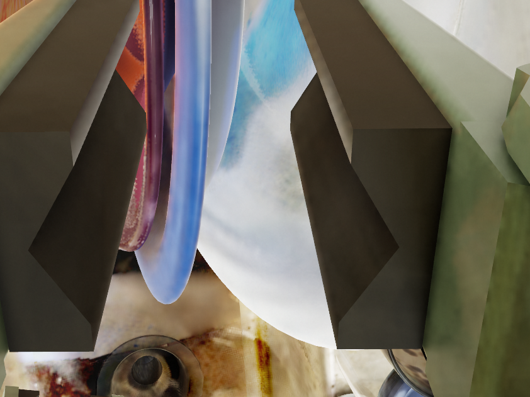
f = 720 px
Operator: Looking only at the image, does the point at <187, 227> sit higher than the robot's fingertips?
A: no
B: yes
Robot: A: no
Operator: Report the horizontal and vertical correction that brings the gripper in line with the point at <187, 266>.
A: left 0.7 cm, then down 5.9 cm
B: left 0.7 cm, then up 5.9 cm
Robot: A: left 0.7 cm, then down 5.9 cm
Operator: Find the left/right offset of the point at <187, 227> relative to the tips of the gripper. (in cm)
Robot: left 0.6 cm
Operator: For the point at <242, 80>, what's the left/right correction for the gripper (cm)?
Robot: right 0.8 cm
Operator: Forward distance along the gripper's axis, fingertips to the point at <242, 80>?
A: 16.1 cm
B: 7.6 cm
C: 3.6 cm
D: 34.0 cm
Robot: A: 16.1 cm
